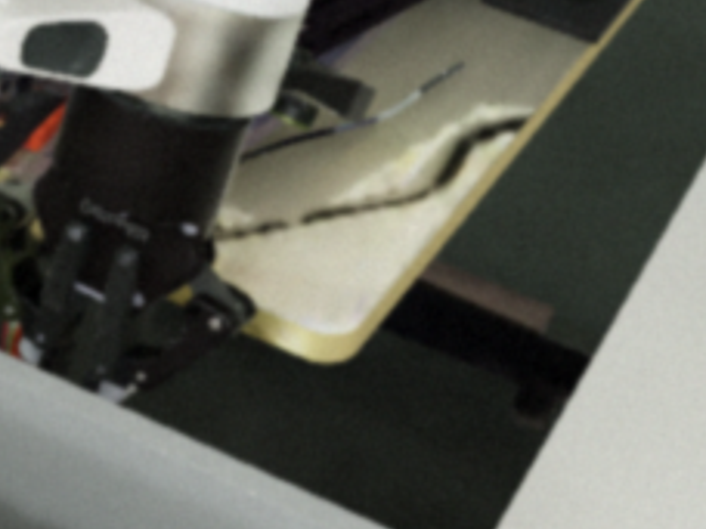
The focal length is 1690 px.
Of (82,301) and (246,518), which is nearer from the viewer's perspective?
(246,518)

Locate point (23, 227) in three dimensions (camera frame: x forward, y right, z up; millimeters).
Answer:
(771, -147, 17)

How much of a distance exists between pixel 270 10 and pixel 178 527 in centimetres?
23.0

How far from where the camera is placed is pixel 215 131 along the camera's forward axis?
2.280ft

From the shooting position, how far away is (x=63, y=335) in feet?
2.528

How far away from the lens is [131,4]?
0.657 meters

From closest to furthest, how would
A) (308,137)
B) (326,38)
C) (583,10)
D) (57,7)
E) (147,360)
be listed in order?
(57,7), (147,360), (308,137), (326,38), (583,10)

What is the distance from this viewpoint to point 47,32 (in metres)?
0.648

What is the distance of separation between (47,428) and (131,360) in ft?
0.151

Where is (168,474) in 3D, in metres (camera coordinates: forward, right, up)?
(0.725, -0.078, -0.089)

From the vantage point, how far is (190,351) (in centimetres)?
73.8

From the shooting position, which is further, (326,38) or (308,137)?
(326,38)

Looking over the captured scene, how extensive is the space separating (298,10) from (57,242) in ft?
0.509

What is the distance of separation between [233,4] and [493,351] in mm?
1182

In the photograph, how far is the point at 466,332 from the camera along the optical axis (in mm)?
1824

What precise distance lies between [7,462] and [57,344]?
5.7cm

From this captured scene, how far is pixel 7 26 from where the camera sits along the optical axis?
0.642 m

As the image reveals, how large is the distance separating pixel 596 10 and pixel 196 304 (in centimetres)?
43.8

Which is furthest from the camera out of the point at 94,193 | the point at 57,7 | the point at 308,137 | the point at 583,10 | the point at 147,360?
the point at 583,10

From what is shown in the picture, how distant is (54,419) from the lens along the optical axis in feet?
2.431

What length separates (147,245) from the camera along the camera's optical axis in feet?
2.402

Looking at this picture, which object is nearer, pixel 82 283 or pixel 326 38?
pixel 82 283

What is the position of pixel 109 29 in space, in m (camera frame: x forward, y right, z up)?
(0.655, -0.092, 0.090)
